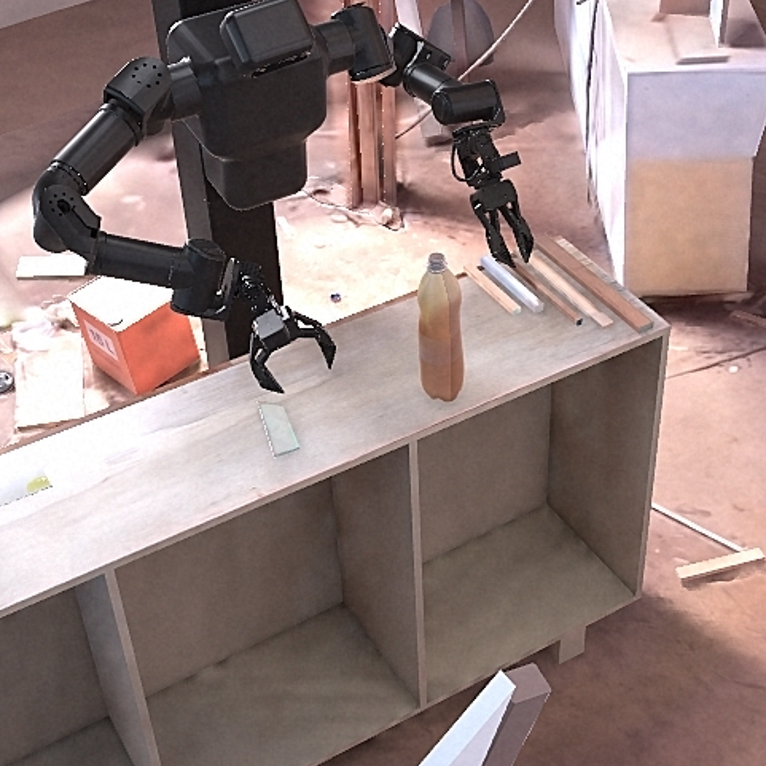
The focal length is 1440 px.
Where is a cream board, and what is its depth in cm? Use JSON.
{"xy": [43, 352], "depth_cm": 431.6}
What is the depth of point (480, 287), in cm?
298.3
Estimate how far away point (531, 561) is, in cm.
346.5
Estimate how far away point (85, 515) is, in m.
2.511
